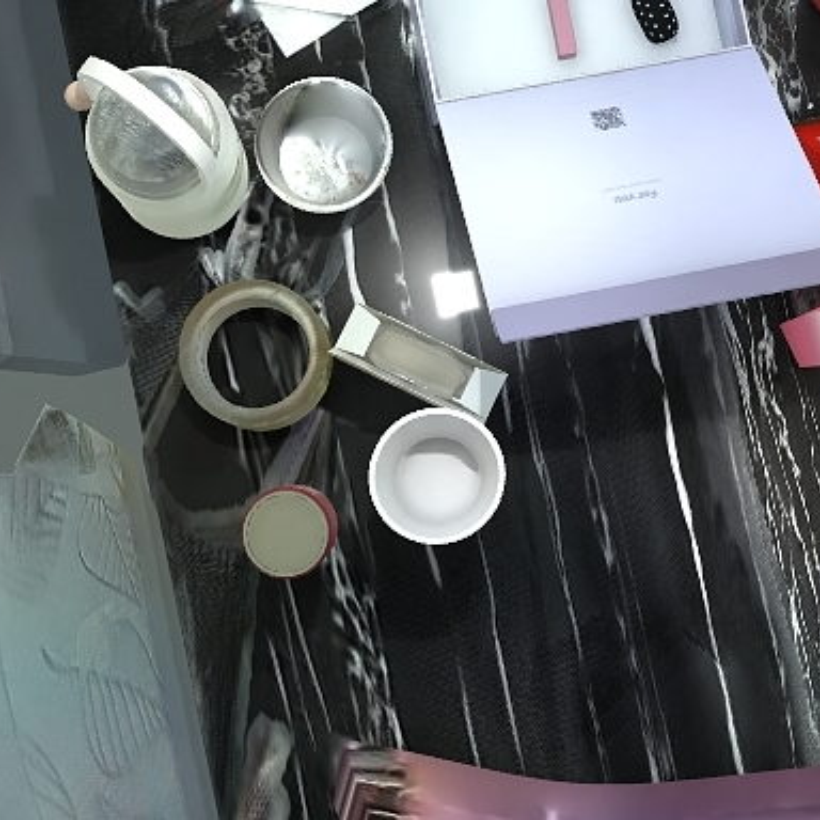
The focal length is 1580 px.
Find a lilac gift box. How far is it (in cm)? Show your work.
Location: (731, 186)
Edge pixels: (452, 173), (783, 111)
Apparent size = √((783 - 452)² + (173 - 111)²) = 337 px
Real size ≈ 22.5 cm
Depth = focal length · real size / apparent size = 1580 · 22.5 / 337 = 105.5 cm
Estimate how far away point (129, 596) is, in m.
1.108
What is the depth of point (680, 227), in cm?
99.2
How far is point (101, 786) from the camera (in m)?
1.031
